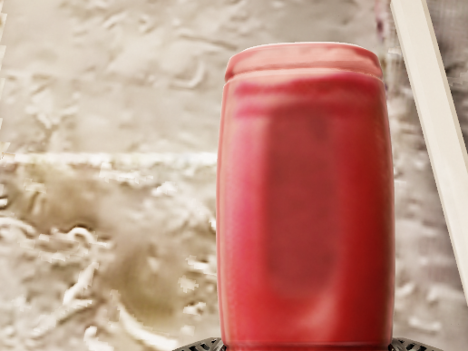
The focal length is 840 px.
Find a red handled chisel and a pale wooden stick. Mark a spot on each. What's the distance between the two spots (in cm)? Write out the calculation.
Red handled chisel: pixel (326, 153), depth ≈ 16.6 cm
Pale wooden stick: pixel (409, 28), depth ≈ 25.8 cm
Gap in the image plane ≈ 4.7 cm
Depth gap = 25.8 − 16.6 = 9.2 cm
Distance = √(gap in the image plane² + depth gap²) = √(4.7² + 9.2²) = 10.3 cm
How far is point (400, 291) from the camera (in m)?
0.25
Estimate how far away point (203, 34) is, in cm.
26.7
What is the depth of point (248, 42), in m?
0.27
